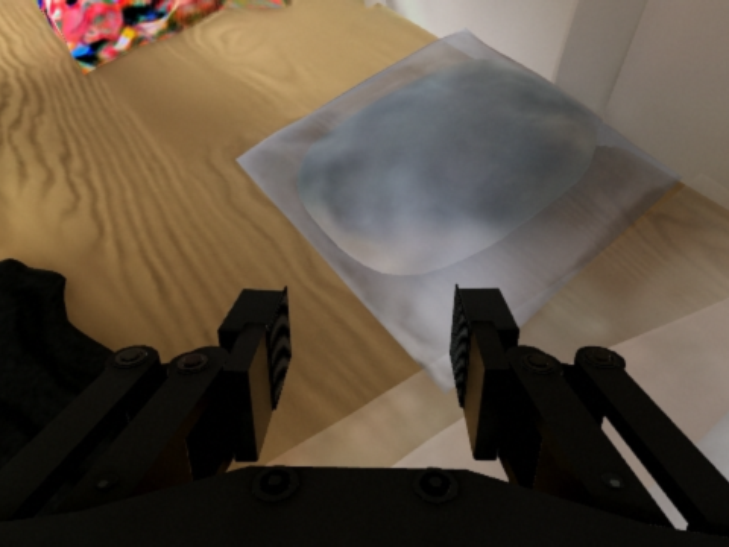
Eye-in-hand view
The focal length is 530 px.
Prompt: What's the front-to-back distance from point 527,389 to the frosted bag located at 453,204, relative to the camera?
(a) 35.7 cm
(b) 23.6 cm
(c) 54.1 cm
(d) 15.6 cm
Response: (b) 23.6 cm

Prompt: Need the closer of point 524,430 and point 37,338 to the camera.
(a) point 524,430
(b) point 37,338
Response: (a) point 524,430

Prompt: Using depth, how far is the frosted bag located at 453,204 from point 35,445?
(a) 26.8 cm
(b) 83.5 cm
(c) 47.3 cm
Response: (a) 26.8 cm

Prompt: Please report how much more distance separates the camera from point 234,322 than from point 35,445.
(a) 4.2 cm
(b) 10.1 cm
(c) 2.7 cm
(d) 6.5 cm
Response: (c) 2.7 cm

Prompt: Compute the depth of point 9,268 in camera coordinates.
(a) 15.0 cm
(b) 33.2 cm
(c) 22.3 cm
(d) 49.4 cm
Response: (b) 33.2 cm

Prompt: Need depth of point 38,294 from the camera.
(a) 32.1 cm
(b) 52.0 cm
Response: (a) 32.1 cm

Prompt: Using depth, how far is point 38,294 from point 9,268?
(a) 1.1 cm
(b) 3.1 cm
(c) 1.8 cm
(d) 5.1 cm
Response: (b) 3.1 cm

